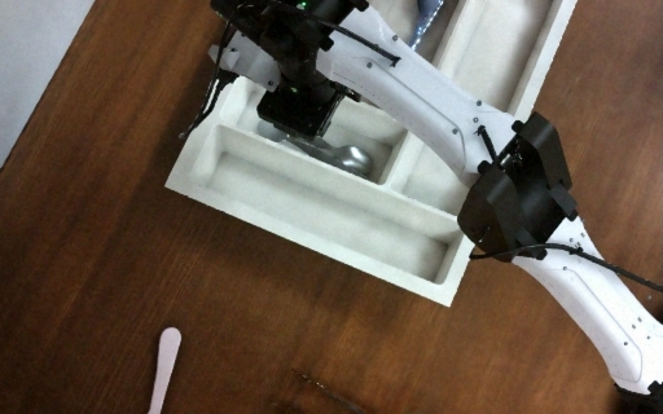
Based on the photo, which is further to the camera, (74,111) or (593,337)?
(74,111)

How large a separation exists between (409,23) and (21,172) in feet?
1.560

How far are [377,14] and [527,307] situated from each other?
1.487 feet

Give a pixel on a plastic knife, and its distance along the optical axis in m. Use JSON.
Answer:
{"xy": [167, 362], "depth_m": 1.492}

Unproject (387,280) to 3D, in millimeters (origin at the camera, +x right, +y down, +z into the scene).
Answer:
(60, 77, 1483)

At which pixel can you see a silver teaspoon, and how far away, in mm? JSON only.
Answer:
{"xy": [359, 159], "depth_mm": 1560}

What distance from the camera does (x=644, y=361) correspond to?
1308 millimetres

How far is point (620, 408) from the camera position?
1498 mm

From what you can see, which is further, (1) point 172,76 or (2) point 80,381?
(1) point 172,76

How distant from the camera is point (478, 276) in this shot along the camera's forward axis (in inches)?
60.61

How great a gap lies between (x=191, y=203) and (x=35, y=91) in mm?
216

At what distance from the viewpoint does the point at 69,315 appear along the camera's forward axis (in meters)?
1.513

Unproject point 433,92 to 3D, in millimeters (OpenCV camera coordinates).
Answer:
(87, -98, 1195)

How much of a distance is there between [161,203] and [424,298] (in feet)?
1.013

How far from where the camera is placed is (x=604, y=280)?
1.279m

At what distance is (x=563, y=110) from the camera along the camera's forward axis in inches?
63.16

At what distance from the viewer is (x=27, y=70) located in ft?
4.978

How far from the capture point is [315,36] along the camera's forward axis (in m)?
1.206

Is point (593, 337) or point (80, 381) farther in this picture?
point (80, 381)
